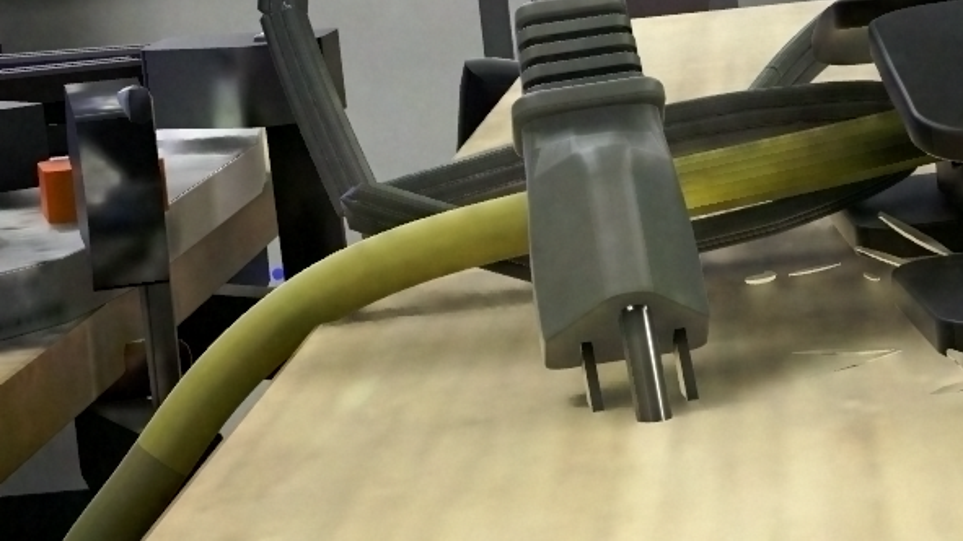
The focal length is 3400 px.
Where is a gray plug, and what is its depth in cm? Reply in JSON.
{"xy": [633, 305], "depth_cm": 44.7}
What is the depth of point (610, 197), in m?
0.449
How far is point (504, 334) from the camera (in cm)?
52.6
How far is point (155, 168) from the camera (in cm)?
70.0
